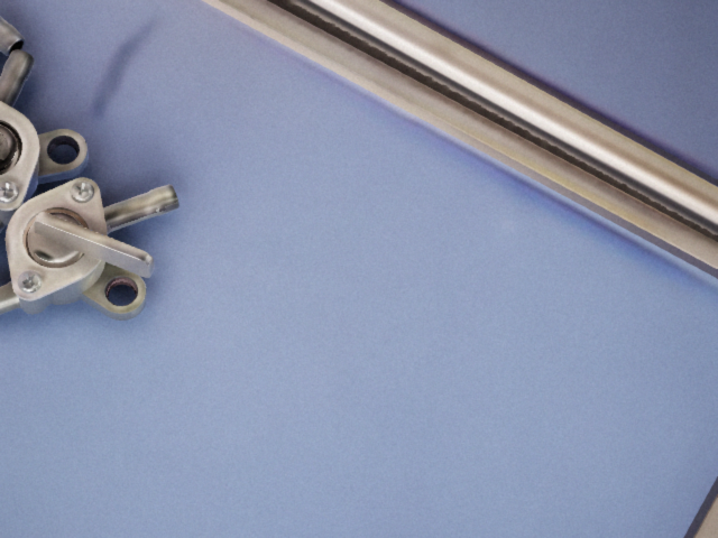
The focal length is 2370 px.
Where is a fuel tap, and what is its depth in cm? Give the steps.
Pixel: (72, 233)
Edges: (84, 301), (95, 182)
Apparent size = sqrt((95 - 84)**2 + (301 - 182)**2) = 120 px
Physical size ~ 2.5 cm
Depth = focal length * physical size / apparent size = 2370 * 2.5 / 120 = 49.4 cm
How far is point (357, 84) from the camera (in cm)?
52.8
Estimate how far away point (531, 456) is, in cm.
49.3
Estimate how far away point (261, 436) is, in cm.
49.1
